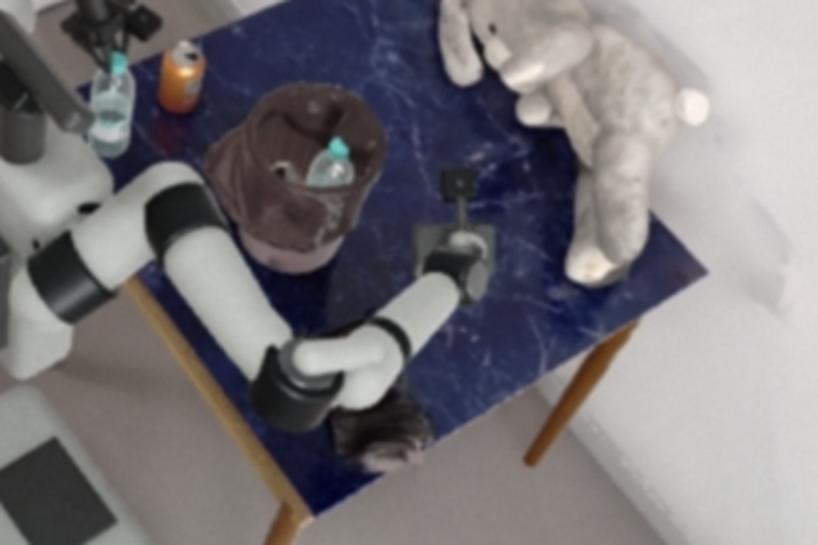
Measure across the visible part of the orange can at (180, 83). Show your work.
Real span ≈ 11.9 cm
Opposite edges: (176, 112), (186, 41)
Span in the image = sqrt((186 - 176)^2 + (112 - 41)^2) = 72 px
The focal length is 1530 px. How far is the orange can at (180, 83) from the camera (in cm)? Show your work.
Depth = focal length * real span / span in the image = 1530 * 11.9 / 72 = 252.9 cm
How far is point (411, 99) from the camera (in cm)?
258.4
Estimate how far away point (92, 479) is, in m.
2.71
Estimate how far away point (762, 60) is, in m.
2.33
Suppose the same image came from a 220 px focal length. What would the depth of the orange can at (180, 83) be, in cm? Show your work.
Depth = focal length * real span / span in the image = 220 * 11.9 / 72 = 36.4 cm
